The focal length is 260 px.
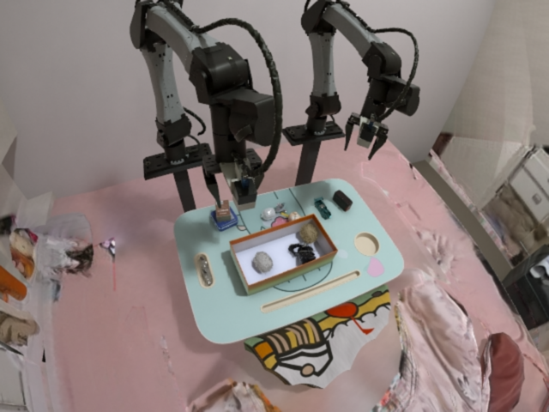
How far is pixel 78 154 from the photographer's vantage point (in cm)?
86.6

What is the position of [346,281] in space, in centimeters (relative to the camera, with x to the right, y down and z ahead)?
(18.9, 19.8, 63.8)

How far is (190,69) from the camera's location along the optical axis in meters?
0.35

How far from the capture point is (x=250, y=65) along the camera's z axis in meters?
0.93

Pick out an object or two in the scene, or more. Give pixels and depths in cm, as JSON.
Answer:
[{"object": "brown fur pom pom", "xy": [305, 233], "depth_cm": 67.5}, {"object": "dark glossy block", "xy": [342, 197], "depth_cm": 76.9}, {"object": "colourful cartoon-patterned fabric", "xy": [298, 357], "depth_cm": 46.8}, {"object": "open rectangular box", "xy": [291, 266], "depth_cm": 65.3}]

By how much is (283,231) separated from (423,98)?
1528 mm

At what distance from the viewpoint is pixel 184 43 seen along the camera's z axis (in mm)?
332

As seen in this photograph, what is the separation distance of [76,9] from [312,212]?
104.1cm

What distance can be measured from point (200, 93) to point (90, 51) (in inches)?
26.79

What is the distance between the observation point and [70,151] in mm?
837

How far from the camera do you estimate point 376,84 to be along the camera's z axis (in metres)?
0.52

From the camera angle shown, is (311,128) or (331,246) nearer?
(331,246)

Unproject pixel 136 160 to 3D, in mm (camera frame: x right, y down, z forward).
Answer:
(-628, -205, 1042)

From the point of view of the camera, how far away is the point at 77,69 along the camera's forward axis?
0.63 m

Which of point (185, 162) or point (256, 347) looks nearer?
point (256, 347)

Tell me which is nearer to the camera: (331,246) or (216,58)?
(216,58)

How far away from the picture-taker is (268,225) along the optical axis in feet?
2.40

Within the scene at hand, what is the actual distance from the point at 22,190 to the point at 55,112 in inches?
18.81
